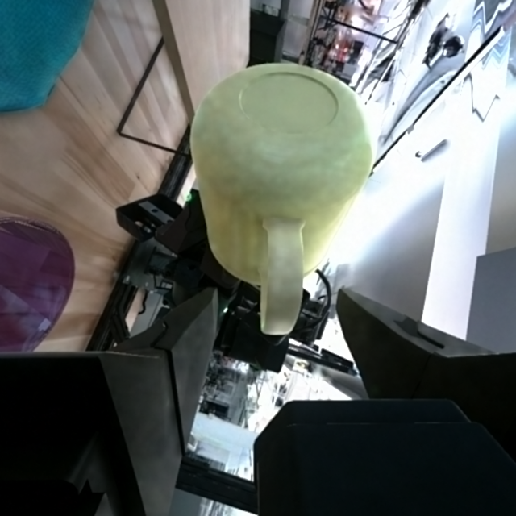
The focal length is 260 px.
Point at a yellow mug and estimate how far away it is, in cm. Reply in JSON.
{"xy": [301, 172], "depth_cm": 8.8}
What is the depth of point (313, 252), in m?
0.133
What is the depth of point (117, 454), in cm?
4.4
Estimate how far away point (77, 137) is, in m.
0.327
